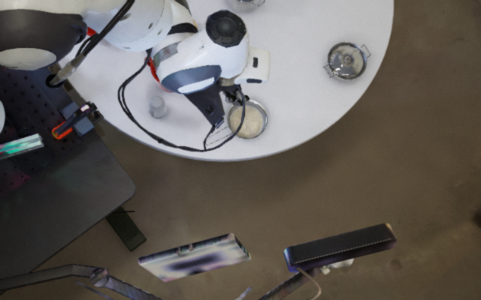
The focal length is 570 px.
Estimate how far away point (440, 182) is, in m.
2.179
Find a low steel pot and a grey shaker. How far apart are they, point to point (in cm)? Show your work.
Low steel pot: pixel (343, 80), depth ≈ 142.7 cm
Grey shaker: pixel (158, 113), depth ≈ 134.5 cm
Offset in the image plane ≈ 46.2 cm
Depth offset = 142.7 - 134.5 = 8.2 cm
Distance = sqrt(offset in the image plane^2 + depth offset^2) = sqrt(46.2^2 + 8.2^2) = 46.9 cm
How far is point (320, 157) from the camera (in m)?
2.159
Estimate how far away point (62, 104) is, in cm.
125.2
